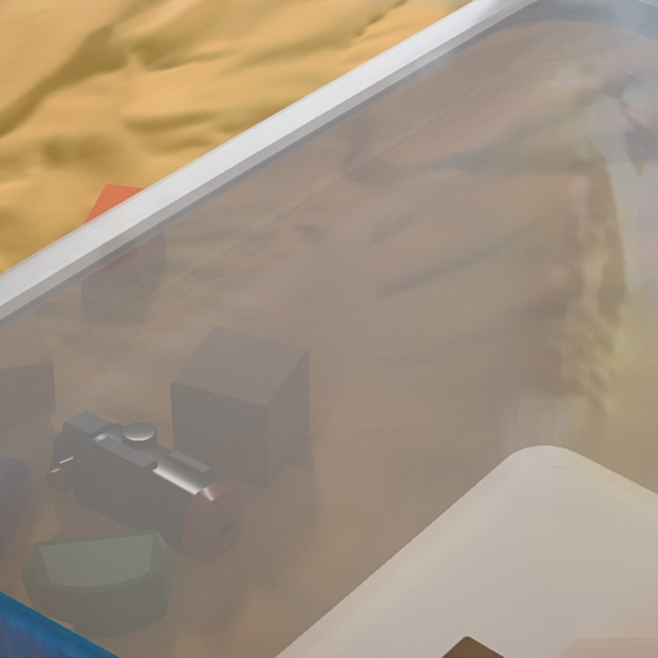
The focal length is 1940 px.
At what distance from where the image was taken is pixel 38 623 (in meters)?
0.29

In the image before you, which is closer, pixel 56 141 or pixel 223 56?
pixel 56 141

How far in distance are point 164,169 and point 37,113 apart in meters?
0.06

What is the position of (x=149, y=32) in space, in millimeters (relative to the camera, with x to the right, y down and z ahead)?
(-71, -117, 764)

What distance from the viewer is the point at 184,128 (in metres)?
0.71

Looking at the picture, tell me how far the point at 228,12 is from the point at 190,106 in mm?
76

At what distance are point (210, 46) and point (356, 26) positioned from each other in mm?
60

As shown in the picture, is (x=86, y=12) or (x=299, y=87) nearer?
(x=299, y=87)

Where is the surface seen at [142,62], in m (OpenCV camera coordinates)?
(-0.072, -0.103, 0.747)

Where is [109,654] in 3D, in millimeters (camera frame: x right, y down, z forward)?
(-33, 49, 290)

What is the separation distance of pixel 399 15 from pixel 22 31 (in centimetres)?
15.0

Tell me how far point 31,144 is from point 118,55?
0.236 ft

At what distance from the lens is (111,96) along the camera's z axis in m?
0.72

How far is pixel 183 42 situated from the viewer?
2.489 ft

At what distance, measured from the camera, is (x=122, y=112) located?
71.4 centimetres

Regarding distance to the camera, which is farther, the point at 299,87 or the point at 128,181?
the point at 299,87

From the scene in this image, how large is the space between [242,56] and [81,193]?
0.11 metres

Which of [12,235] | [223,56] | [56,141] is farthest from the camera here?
[223,56]

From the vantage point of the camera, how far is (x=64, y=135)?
2.299 ft

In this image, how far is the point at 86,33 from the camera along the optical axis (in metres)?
0.76

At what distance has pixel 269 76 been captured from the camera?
0.74m

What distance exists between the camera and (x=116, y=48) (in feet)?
2.47

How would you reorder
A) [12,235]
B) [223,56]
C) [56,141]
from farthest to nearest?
[223,56], [56,141], [12,235]
